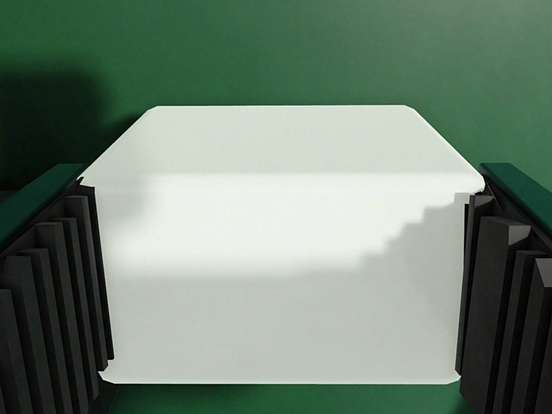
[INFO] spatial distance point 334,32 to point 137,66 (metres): 0.05
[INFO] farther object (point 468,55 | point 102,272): point 468,55
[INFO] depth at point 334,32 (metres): 0.16
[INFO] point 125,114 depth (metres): 0.17
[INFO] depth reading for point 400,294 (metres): 0.07
